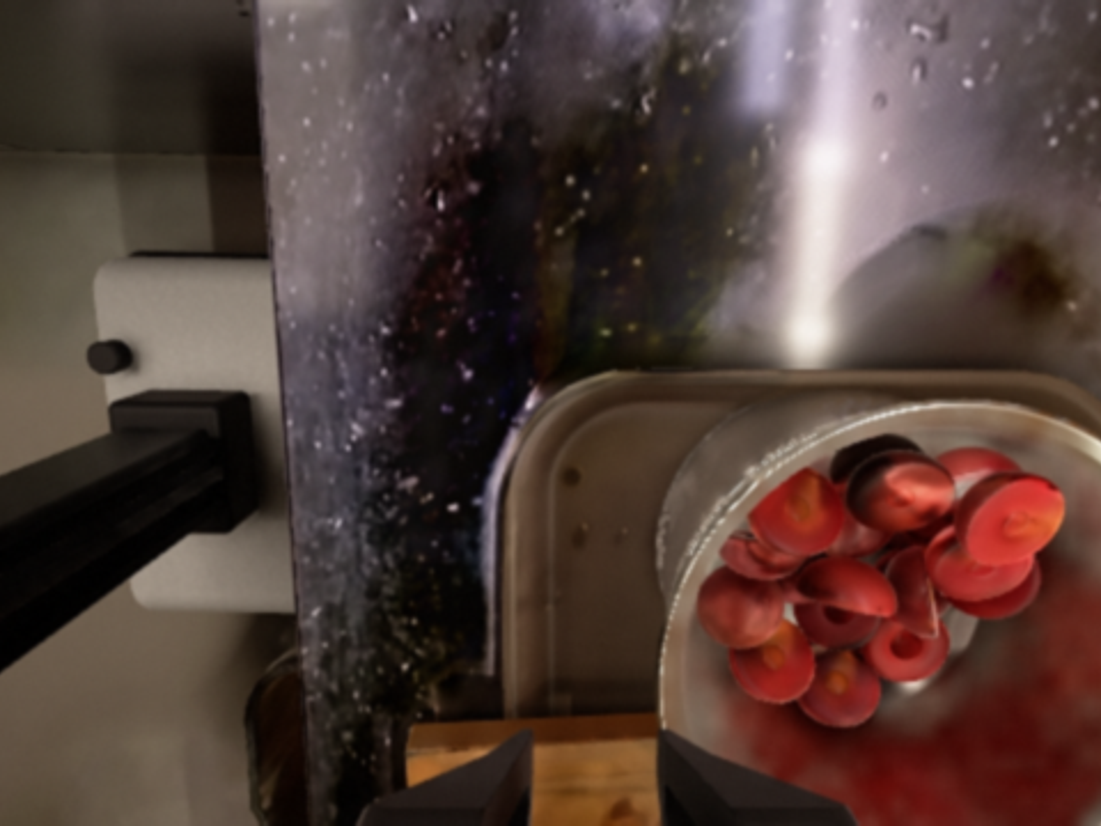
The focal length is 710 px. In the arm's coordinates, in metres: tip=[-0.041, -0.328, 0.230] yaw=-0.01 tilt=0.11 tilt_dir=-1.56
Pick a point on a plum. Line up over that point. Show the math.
Plum: at (742, 609)
Going straight down, the gripper lands at: (585, 525)
Error right in the image ≈ 0.060 m
Error up in the image ≈ -0.010 m
Image right, in the arm's axes = (cos(yaw), sin(yaw)) = (cos(-0.01), sin(-0.01)) = (1.000, -0.010)
Image up, in the arm's axes = (-sin(yaw), cos(yaw)) = (0.010, 1.000)
Move = error right × image right + error up × image up = 0.060 × (1.000, -0.010) + (-0.010) × (0.010, 1.000) = (0.060, -0.011) m
Target = tip + move = (-0.041, -0.328) + (0.060, -0.011) = (0.019, -0.339) m
Distance to move = √(0.060² + (-0.011)²) = 0.061 m
Already lined up (within 0.02 m)? 0.061 ≥ 0.02, so no
